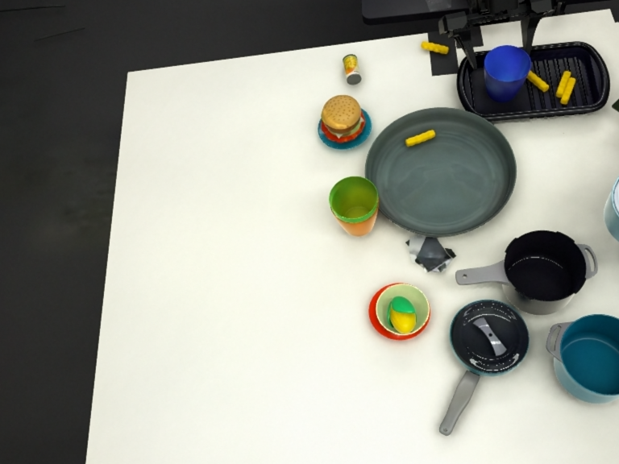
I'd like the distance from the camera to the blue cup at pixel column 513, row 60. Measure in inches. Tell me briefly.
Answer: 46.2 inches.
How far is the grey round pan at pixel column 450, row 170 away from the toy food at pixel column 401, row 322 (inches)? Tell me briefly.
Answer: Around 12.2 inches, point to point.
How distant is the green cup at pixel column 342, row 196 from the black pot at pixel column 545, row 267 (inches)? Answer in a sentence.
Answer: It's about 13.4 inches.
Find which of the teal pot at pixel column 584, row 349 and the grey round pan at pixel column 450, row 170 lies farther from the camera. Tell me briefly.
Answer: The grey round pan, I'd say.
